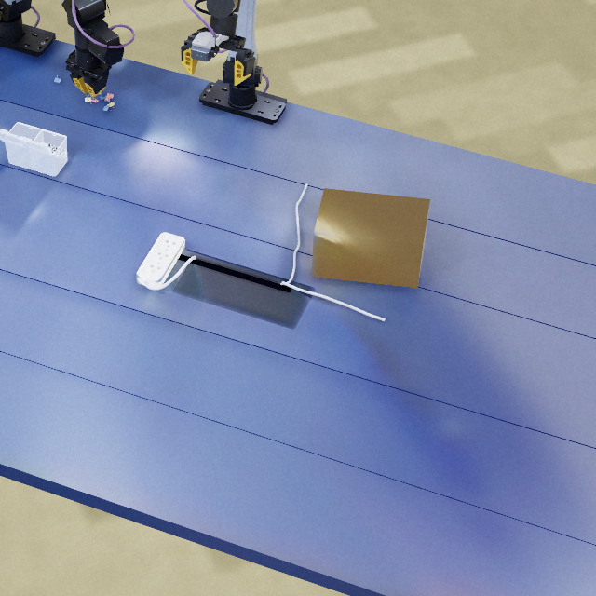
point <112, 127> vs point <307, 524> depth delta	0.76 m.
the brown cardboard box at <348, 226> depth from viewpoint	3.32 m.
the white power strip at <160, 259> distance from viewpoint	3.39 m.
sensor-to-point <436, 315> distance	3.33 m.
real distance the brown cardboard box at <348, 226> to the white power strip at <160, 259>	0.41 m.
